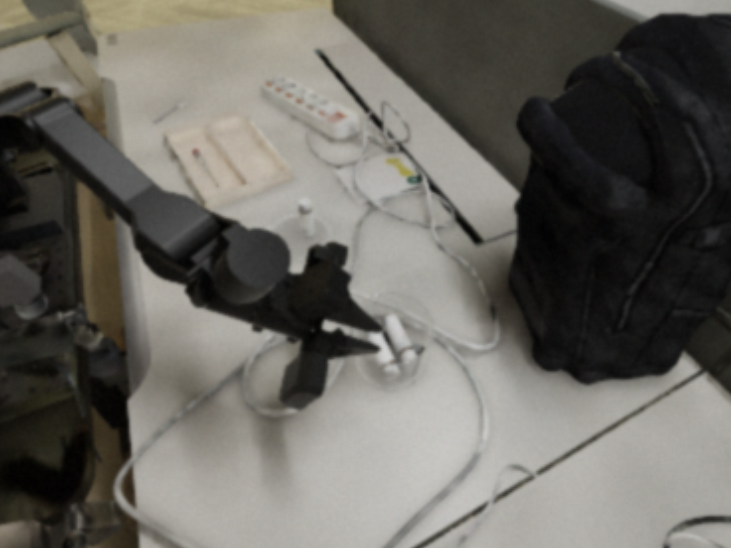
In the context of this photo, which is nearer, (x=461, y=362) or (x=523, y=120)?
(x=523, y=120)

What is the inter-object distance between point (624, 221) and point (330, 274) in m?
0.313

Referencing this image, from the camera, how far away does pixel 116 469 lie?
1359mm

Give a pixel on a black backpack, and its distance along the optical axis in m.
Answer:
(626,124), 0.445 m

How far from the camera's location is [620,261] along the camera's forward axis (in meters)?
0.523

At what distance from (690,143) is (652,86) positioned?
0.077 metres

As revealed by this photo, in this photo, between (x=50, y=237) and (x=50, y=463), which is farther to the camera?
(x=50, y=237)

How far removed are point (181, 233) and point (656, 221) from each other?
48.8cm

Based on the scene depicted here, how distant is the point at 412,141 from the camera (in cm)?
105.1

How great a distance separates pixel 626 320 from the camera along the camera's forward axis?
0.587 metres

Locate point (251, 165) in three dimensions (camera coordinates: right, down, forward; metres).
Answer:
(-0.232, -0.253, 0.996)

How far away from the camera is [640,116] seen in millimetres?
432

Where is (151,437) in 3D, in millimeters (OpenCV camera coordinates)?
(-255, 186, 647)

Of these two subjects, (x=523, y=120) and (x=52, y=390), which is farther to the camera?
(x=52, y=390)

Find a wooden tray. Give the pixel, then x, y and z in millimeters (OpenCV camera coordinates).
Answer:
[253, 159], at (-232, -269, 1010)

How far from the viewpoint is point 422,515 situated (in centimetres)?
57.6

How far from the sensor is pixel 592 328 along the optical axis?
0.602m

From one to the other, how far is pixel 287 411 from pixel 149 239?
11.48 inches

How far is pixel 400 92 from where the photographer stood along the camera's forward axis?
47.17 inches

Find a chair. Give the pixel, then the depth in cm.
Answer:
(68, 46), 161.3 cm
